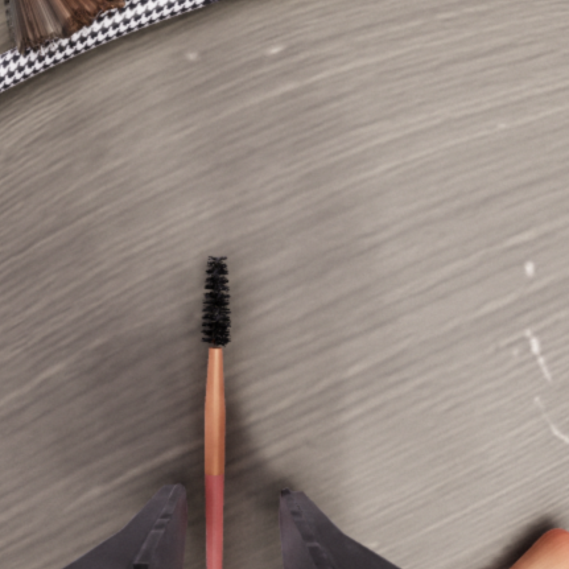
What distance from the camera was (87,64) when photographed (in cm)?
14.1

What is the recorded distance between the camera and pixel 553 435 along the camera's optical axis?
0.497ft

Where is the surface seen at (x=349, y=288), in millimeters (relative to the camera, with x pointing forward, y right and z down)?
(146, 17, 1)

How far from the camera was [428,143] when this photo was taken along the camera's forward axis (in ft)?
0.485

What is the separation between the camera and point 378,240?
0.147m

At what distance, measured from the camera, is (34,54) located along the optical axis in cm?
12.7

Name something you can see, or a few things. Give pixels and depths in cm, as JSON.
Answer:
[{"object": "spoolie brush", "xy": [214, 427], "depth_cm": 13.8}]

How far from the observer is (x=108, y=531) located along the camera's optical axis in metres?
0.141

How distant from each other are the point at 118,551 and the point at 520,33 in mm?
172

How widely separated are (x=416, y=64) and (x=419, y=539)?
0.446ft

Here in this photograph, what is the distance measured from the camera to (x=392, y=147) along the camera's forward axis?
147mm

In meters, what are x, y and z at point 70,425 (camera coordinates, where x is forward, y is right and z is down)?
(0.140, -0.058, 0.036)

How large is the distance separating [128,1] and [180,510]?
13.0 centimetres

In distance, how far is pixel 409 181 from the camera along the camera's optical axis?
0.148 m

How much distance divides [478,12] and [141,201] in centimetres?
11.1
